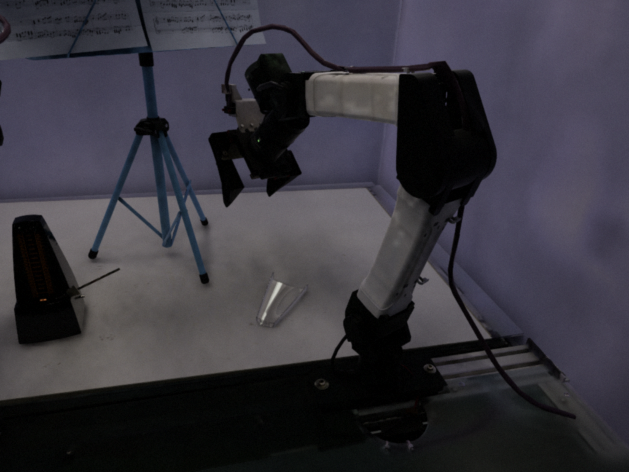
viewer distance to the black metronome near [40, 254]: 72.2cm
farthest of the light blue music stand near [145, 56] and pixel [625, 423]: the light blue music stand near [145, 56]
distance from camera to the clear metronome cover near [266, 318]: 83.6cm
